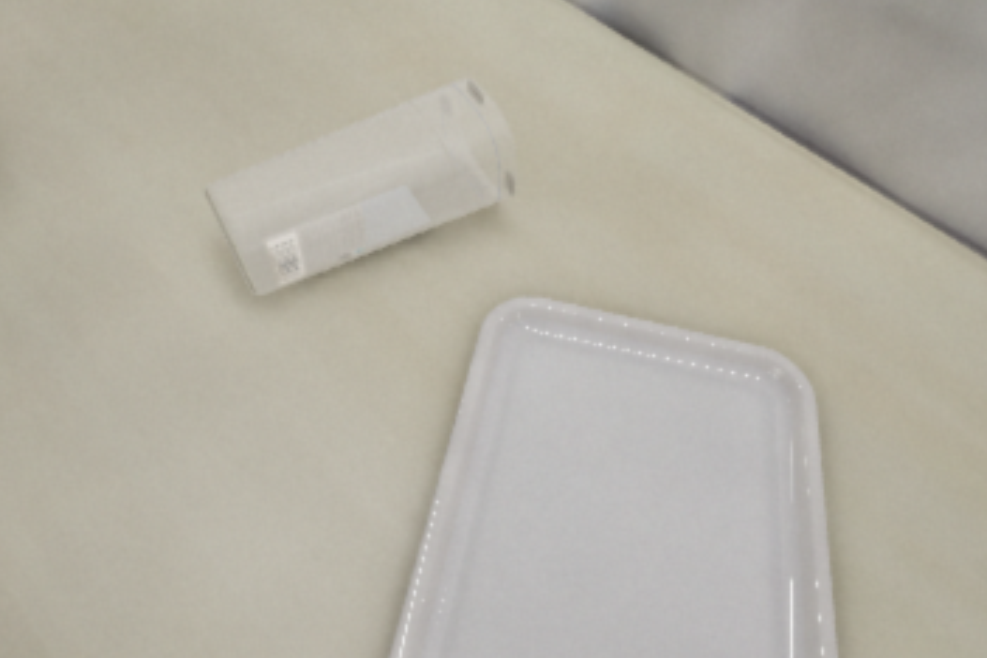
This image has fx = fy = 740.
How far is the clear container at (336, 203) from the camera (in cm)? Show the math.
Real size: about 16.7 cm
Edge pixels: (228, 245), (508, 128)
Apparent size = sqrt((508 - 228)^2 + (245 - 128)^2) = 303 px
Distance = focal length * real size / apparent size = 740 * 16.7 / 303 = 40.8 cm
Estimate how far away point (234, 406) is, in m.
0.38
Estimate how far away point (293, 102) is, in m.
0.54
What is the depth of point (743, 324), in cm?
45.9
